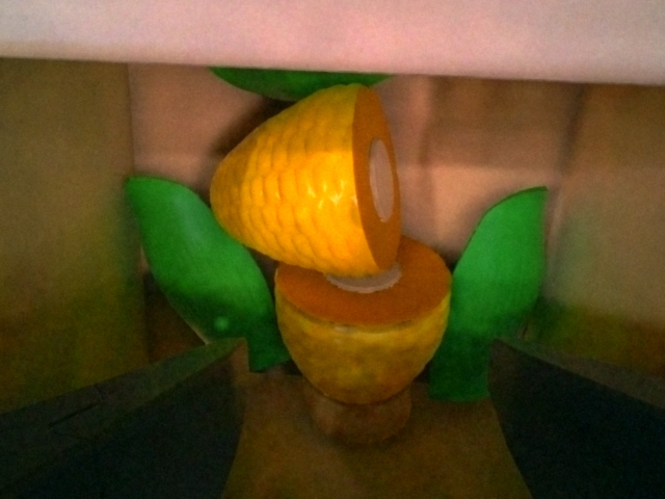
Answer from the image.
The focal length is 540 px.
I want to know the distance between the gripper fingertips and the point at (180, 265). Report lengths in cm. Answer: approx 4.7 cm
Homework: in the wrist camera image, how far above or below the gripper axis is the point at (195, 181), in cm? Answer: Estimate: 2.4 cm up.
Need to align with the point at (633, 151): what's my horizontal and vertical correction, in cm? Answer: That's 4.9 cm to the right and 3.6 cm up.
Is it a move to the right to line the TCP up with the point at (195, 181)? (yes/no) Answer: no
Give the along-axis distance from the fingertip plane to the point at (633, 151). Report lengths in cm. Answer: Around 1.2 cm to go.
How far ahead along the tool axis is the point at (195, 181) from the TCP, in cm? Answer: The point at (195, 181): 3.9 cm.
